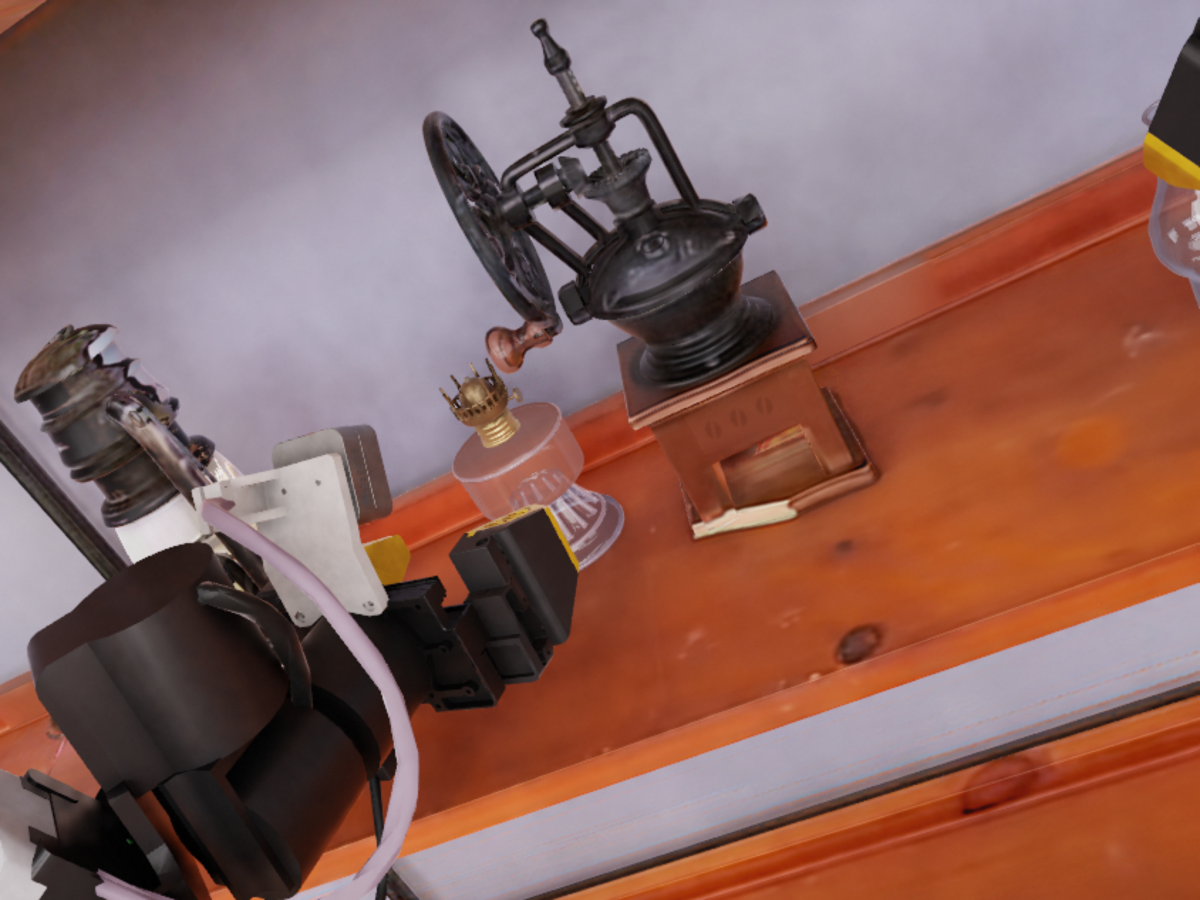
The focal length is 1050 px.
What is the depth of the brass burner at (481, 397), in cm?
56.0
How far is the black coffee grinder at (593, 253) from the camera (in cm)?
49.5
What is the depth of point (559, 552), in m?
0.468
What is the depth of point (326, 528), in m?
0.427
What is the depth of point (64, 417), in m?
0.515
